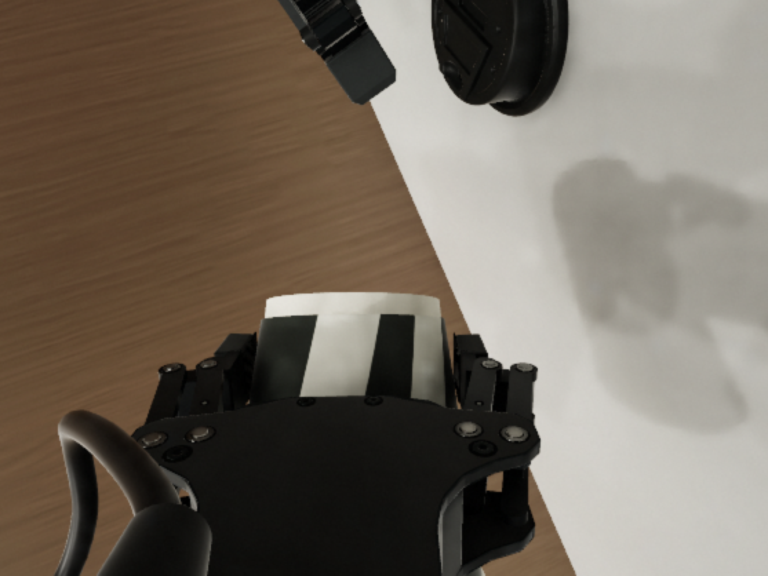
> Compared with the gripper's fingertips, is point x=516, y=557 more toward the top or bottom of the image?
bottom
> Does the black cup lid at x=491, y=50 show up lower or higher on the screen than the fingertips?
higher
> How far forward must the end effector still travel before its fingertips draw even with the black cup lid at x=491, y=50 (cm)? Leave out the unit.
7.4
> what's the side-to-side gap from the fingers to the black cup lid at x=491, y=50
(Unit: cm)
right by 5.4
